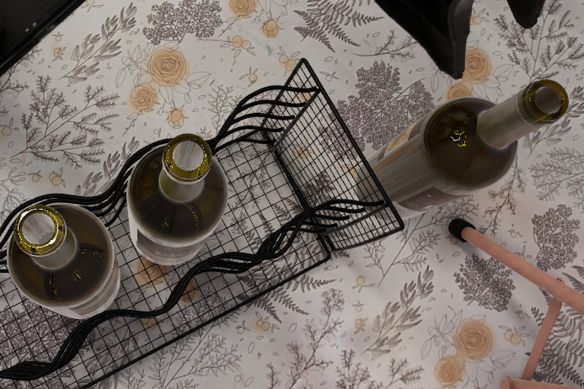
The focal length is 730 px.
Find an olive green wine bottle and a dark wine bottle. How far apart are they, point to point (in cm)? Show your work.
Olive green wine bottle: pixel (473, 161), depth ≈ 54.4 cm
Dark wine bottle: pixel (170, 226), depth ≈ 51.2 cm
Offset in the image plane ≈ 22.8 cm
Depth offset = 54.4 - 51.2 = 3.2 cm
Total distance = √(offset in the image plane² + depth offset²) = √(22.8² + 3.2²) = 23.0 cm
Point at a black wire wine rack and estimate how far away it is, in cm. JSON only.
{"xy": [34, 369], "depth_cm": 57.5}
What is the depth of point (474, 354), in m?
0.729
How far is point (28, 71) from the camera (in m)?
0.733
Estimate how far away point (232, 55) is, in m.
0.759
